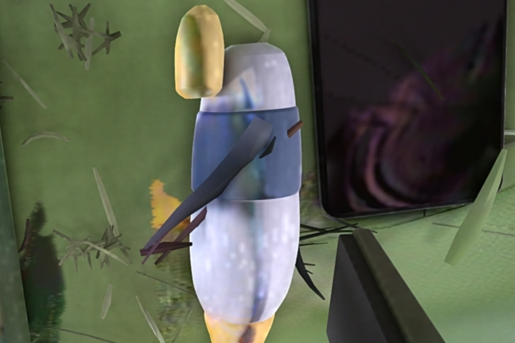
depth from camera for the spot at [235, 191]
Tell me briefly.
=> It's 22.1 cm away.
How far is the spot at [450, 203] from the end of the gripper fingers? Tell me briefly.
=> Around 18.8 cm, I'd say.
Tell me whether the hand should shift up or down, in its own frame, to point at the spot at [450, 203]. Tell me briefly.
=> Move down.
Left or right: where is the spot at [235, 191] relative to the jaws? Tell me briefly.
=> For the spot at [235, 191], it's right.
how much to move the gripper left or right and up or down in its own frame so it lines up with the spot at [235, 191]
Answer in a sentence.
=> Move the gripper 2.3 cm to the right and 1.8 cm down.
